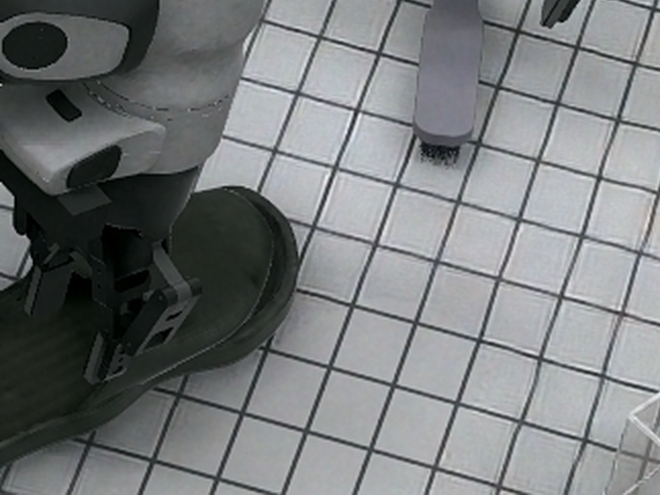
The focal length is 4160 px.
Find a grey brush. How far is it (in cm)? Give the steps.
Position in the image: (440, 105)
Endpoints: (421, 45), (481, 51)
Span in the image = sqrt((481 - 421)**2 + (51 - 45)**2) = 60 px
Physical span ~ 3.7 cm
Depth = focal length * physical span / span in the image = 4160 * 3.7 / 60 = 256.5 cm
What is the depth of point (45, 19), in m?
2.04
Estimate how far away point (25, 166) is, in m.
2.12
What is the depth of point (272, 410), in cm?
240.0
